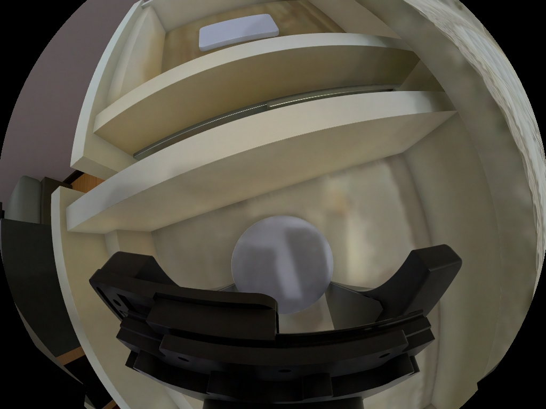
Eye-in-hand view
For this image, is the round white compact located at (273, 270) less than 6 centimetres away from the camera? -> No.
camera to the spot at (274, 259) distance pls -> 13.3 centimetres.
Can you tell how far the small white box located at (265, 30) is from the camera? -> 18.5 centimetres.
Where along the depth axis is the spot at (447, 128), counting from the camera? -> 10.3 centimetres.
